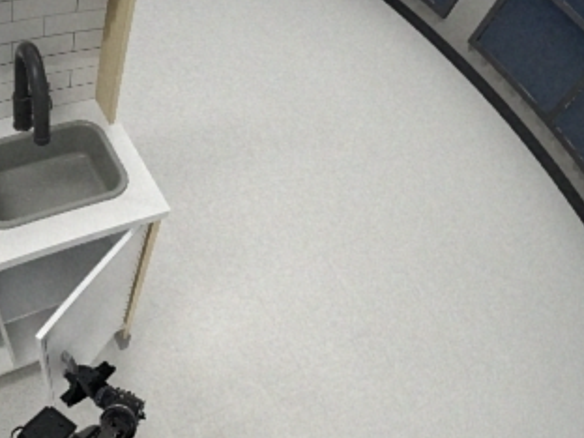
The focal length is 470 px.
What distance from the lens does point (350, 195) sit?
1.804 m

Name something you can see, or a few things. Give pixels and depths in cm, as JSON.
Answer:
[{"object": "white cabinet door", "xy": [73, 322], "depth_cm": 61.2}]

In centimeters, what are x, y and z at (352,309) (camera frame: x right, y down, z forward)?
(19.8, 28.4, 147.5)

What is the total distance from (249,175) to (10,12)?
3.760ft

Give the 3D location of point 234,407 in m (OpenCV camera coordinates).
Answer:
(-0.138, 0.480, 1.123)

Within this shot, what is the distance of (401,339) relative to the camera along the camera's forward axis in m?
1.490

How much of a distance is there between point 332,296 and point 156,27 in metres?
1.485

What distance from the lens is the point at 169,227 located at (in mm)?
1374

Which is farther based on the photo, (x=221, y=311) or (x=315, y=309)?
(x=315, y=309)

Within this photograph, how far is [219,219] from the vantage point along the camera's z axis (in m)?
1.469

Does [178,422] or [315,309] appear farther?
[315,309]

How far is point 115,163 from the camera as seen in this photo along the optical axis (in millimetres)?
692

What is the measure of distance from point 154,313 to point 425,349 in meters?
0.909

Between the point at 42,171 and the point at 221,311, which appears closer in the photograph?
the point at 42,171

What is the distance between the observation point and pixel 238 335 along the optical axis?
4.105 feet

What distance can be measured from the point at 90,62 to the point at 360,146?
4.819 feet

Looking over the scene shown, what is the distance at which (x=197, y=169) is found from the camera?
156.4cm

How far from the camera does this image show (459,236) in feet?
6.451
